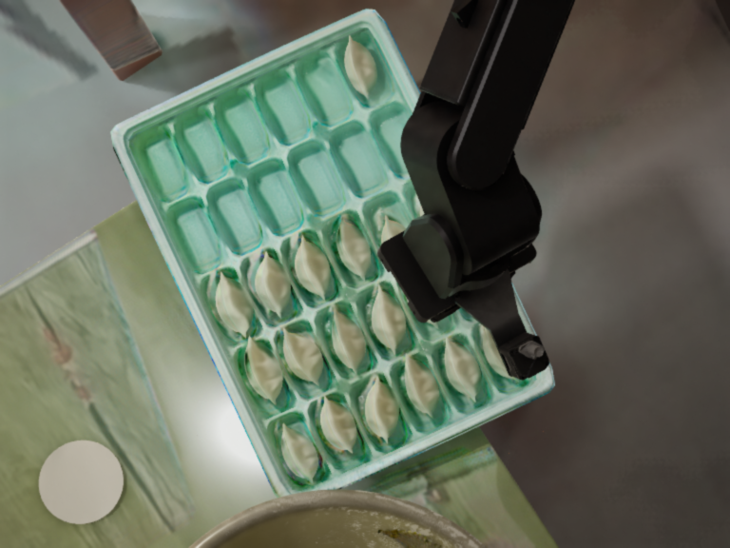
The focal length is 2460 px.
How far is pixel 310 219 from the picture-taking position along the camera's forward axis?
192.8cm

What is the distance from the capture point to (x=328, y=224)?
1933mm

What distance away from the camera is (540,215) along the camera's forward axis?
1717 millimetres

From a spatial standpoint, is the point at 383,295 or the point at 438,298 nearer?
the point at 438,298

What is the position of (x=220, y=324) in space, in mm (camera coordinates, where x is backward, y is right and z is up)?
(-1933, -113, -40)

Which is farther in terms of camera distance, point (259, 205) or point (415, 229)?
point (259, 205)

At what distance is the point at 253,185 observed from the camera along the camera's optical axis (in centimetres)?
194.6

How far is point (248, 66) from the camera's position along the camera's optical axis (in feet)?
6.332

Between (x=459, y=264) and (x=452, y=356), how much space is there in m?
0.212

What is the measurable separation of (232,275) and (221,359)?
7.1 centimetres

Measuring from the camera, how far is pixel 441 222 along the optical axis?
1.693 meters

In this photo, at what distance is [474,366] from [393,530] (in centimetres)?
15.6

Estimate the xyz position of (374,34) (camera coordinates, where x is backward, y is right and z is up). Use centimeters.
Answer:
(-193.9, 0.7, 18.9)

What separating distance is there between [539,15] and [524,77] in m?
0.043

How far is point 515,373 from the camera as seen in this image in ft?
5.824

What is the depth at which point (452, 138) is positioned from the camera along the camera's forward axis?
5.435 feet
